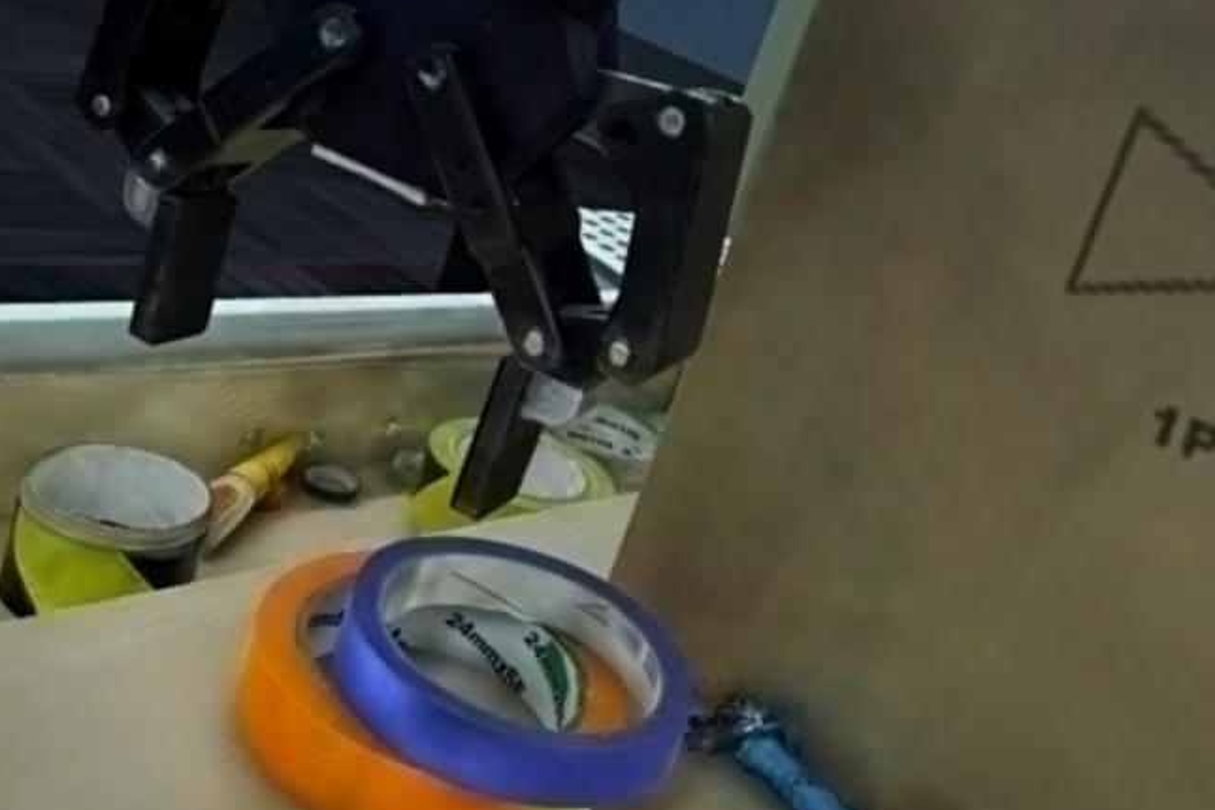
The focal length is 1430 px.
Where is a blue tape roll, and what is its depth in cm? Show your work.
Location: (573, 780)
Opposite edges: (343, 617), (683, 731)
Span in the image = √((683 − 343)² + (731 − 617)²) = 359 px
Actual span ≈ 9.0 cm
Depth = focal length × actual span ÷ span in the image = 1430 × 9.0 ÷ 359 = 35.8 cm
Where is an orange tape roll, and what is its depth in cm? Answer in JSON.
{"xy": [296, 609], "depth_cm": 38.5}
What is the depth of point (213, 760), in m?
0.356
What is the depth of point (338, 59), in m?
0.294
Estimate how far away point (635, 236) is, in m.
0.280
